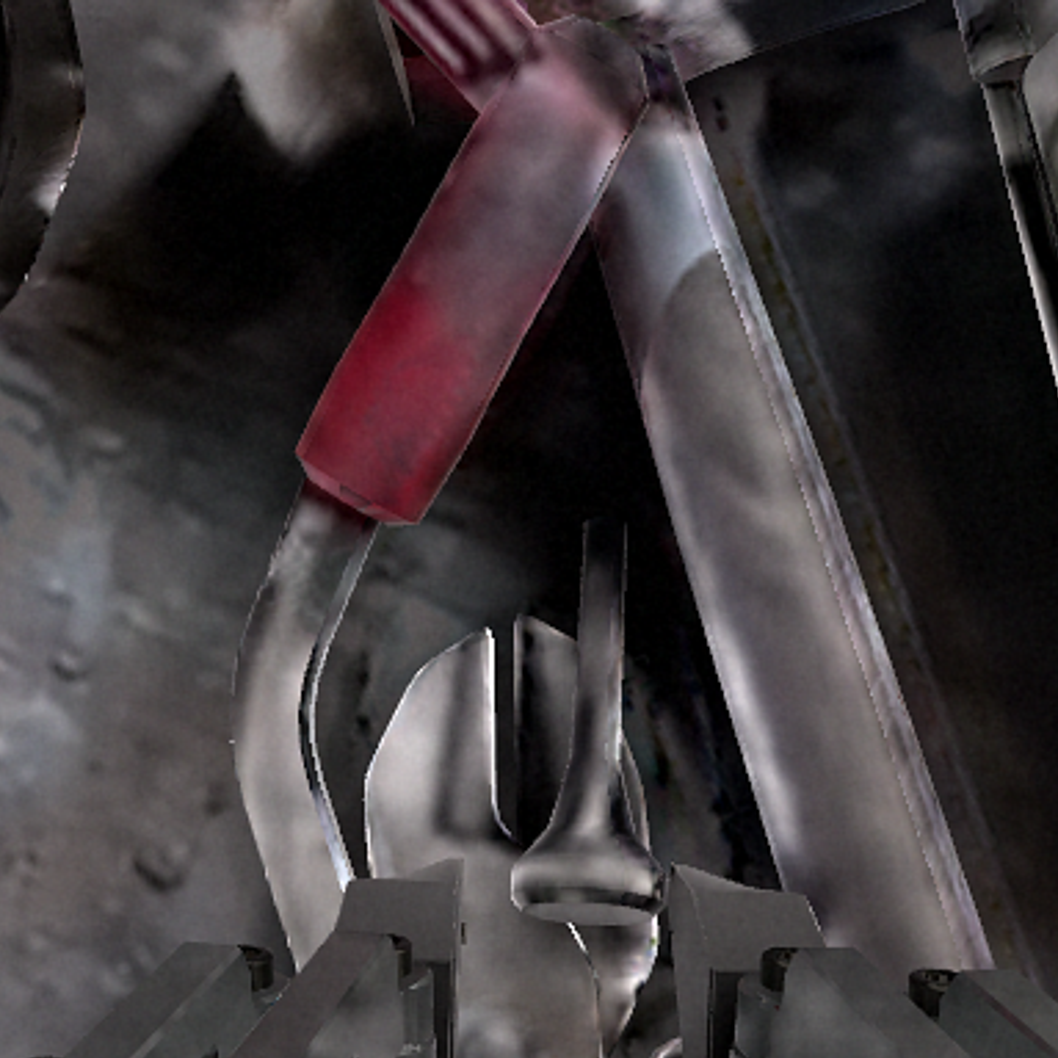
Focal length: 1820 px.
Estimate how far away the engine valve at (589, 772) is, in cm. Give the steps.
Actual span ≈ 5.7 cm
Edge pixels: (589, 519), (589, 925)
Span in pixels = 925 - 519 = 406 px
Distance from the camera = focal length · actual span / span in pixels = 1820 · 5.7 / 406 = 25.6 cm
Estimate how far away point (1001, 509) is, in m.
0.27
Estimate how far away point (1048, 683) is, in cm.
26.8
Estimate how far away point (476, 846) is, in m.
0.26
